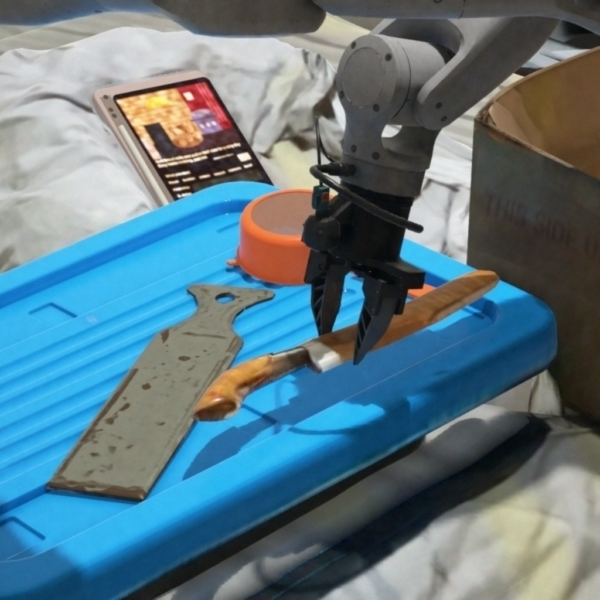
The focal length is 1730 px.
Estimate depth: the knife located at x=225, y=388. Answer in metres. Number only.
1.50
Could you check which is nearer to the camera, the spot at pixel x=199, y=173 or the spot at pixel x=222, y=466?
spot at pixel x=222, y=466
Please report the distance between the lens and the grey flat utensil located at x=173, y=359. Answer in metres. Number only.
1.66
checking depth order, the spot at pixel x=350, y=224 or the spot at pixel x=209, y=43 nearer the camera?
spot at pixel x=350, y=224
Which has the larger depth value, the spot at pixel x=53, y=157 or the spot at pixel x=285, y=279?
spot at pixel x=53, y=157
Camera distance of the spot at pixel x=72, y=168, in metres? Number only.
2.08
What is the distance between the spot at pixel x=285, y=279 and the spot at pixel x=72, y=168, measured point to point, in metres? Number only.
0.41
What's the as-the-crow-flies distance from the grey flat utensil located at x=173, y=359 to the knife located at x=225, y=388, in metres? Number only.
0.18
